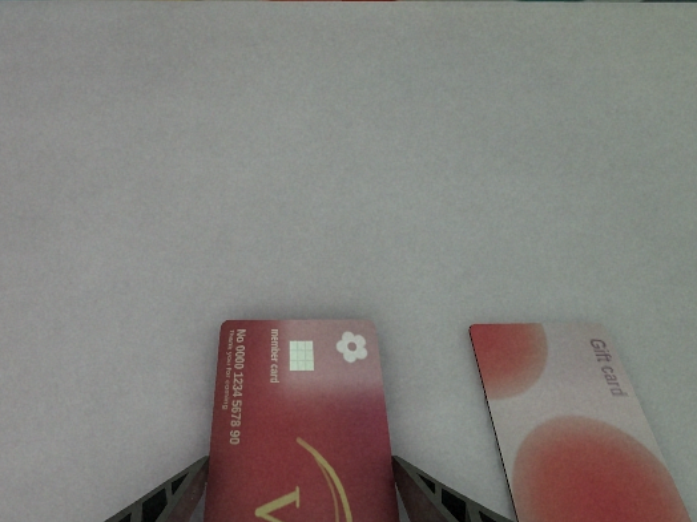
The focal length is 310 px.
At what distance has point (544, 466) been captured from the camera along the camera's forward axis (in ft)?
0.391

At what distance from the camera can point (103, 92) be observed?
0.155m

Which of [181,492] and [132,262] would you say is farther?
[132,262]

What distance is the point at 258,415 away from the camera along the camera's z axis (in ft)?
0.307

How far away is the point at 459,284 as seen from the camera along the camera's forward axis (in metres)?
0.145

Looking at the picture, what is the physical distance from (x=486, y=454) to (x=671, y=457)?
6.3cm

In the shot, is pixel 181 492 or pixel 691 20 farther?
pixel 691 20

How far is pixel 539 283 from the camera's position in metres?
0.152

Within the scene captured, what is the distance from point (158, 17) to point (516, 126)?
23.6cm

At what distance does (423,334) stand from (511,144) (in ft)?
0.393

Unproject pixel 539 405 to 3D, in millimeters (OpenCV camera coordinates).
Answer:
(64, 51, 127)

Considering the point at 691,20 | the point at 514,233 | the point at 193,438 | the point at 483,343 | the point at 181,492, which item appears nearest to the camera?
the point at 181,492

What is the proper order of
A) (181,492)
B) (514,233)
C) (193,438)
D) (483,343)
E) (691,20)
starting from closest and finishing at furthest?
(181,492), (193,438), (483,343), (514,233), (691,20)

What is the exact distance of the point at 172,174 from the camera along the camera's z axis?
0.141 m

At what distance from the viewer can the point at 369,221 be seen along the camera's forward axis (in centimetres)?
15.0

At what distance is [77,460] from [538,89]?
11.27 inches

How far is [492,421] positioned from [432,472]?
2.7 centimetres

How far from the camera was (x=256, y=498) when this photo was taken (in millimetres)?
85

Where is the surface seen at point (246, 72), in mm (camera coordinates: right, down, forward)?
(-64, -115, 180)

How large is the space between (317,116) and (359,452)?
159mm

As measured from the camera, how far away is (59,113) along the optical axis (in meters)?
0.143

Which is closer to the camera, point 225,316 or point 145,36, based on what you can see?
point 225,316

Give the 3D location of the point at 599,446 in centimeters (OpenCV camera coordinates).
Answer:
(8.0, 6.3, 12.6)
